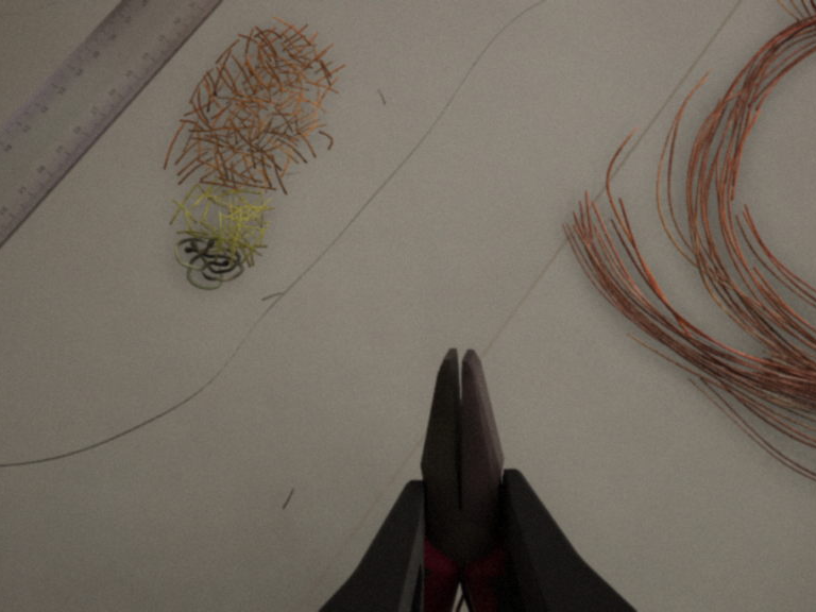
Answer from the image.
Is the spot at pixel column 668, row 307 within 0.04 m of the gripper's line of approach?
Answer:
No
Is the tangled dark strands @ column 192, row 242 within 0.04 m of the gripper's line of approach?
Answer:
No
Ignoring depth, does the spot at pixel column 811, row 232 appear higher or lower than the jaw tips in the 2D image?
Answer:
The spot at pixel column 811, row 232 is higher in the 2D image.
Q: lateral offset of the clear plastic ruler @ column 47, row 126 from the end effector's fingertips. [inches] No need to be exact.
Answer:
That's 6 in left.
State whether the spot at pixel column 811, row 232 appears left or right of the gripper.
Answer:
Right for the spot at pixel column 811, row 232.
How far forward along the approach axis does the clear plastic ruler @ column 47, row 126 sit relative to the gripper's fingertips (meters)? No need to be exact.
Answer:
0.15 m or so.
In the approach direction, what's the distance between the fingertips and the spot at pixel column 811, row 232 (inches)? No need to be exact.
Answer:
5 in along the approach axis.
